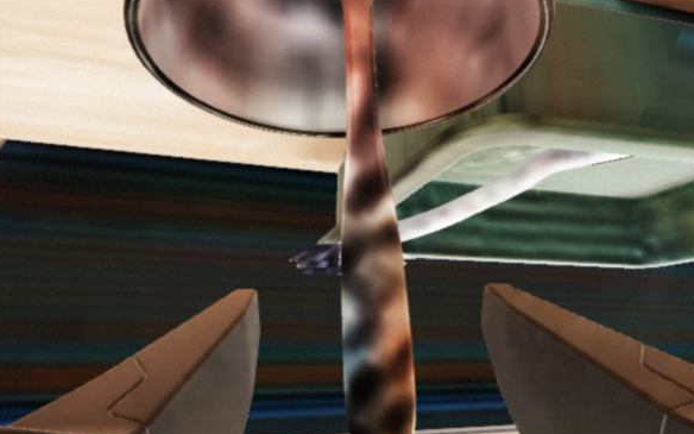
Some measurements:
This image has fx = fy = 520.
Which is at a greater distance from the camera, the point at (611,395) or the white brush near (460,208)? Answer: the white brush near (460,208)
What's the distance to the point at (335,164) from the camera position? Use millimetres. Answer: 457 mm
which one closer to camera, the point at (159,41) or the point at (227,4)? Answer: the point at (159,41)
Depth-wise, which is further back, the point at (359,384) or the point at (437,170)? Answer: the point at (437,170)
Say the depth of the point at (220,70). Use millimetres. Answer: 119 mm
